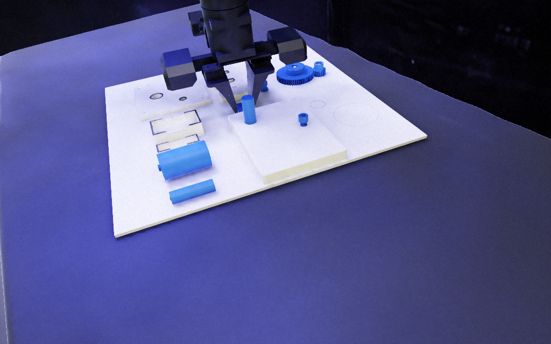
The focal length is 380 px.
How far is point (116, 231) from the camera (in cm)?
39.7
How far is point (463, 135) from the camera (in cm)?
48.2
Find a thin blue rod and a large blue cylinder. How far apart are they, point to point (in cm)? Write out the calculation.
Thin blue rod: at (179, 193), depth ≈ 41.4 cm
Large blue cylinder: at (173, 166), depth ≈ 43.7 cm
Difference in the image plane ≈ 3.2 cm
Depth difference = 43.7 - 41.4 = 2.3 cm
Straight-line distance = √(difference in the image plane² + depth difference²) = √(3.2² + 2.3²) = 3.9 cm
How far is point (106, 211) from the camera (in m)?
0.431
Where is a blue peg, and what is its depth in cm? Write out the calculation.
Location: (250, 105)
Edge pixels: (246, 95), (251, 124)
Size in pixels = √((251 - 246)² + (124 - 95)²) = 29 px
True size ≈ 3.9 cm
Distance from the camera = focal length · true size / size in pixels = 380 · 3.9 / 29 = 51.1 cm
